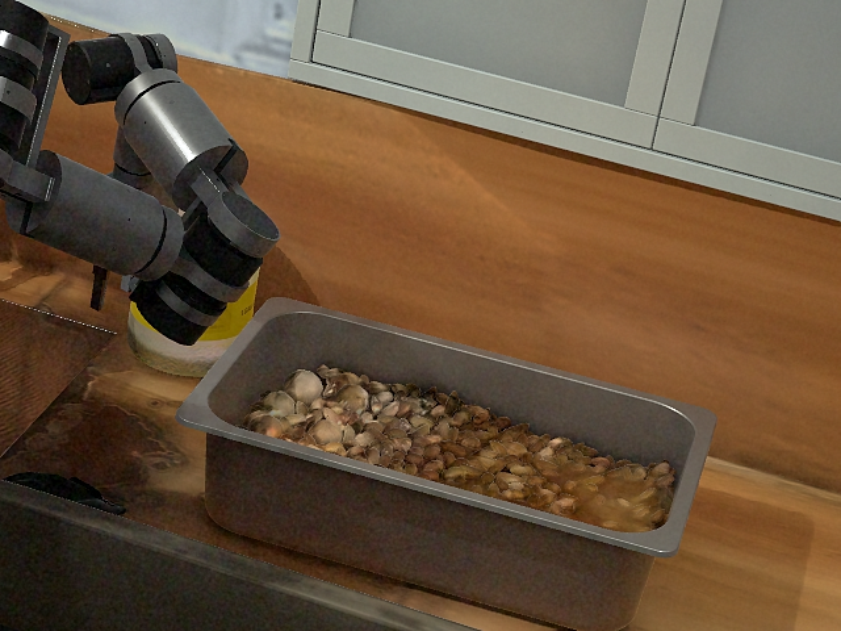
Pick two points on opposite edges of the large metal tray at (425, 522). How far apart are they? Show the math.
Physical size ≈ 52.9 cm
Edge pixels: (191, 391), (684, 531)
Size in pixels = √((684 − 191)² + (531 − 391)²) = 512 px
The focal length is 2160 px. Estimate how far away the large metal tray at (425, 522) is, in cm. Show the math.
Distance = focal length × physical size ÷ size in pixels = 2160 × 52.9 ÷ 512 = 223.2 cm
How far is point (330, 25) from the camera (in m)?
2.520
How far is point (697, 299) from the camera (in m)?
2.536
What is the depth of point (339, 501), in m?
2.219
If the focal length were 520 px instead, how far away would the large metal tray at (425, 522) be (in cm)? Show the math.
Distance = focal length × physical size ÷ size in pixels = 520 × 52.9 ÷ 512 = 53.7 cm
